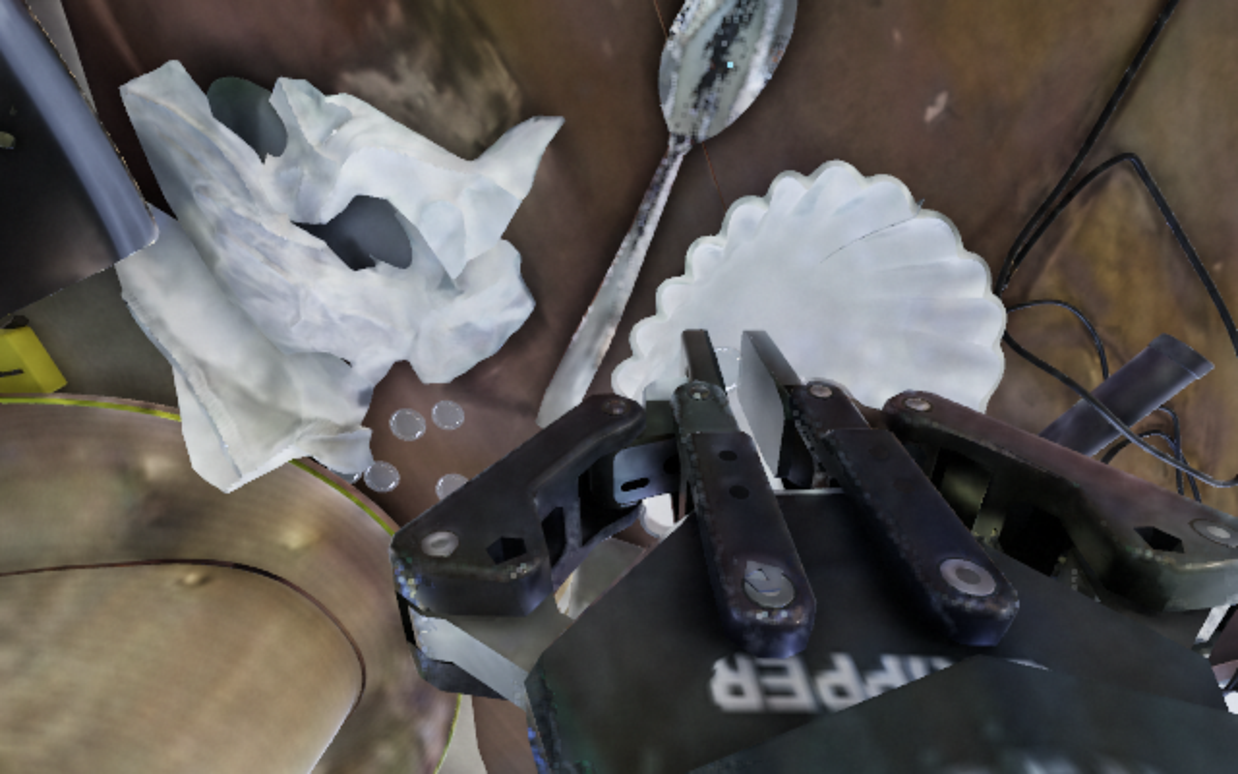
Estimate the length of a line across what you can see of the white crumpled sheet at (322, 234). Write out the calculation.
Real span ~ 14.8 cm
Edge pixels: (290, 460), (343, 93)
Span in pixels = sqrt((343 - 290)**2 + (460 - 93)**2) = 371 px
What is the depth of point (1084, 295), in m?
0.265
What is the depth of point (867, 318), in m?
0.257
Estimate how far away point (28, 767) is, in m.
0.220
